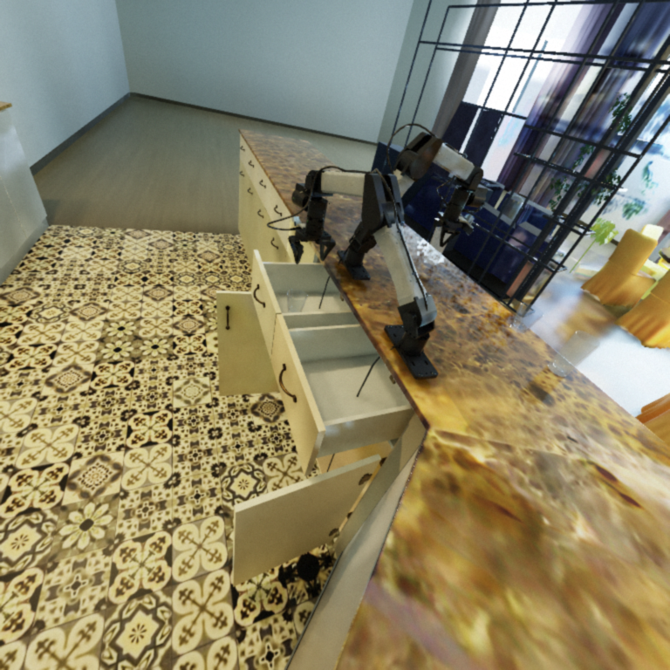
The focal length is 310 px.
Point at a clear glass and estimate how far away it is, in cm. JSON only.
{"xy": [524, 313], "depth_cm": 103.8}
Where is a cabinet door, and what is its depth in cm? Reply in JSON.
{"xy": [259, 550], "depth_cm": 95.8}
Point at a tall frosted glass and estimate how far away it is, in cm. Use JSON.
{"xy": [587, 345], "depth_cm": 86.1}
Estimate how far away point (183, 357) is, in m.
1.965
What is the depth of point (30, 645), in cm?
97.5
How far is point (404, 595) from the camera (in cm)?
45.0
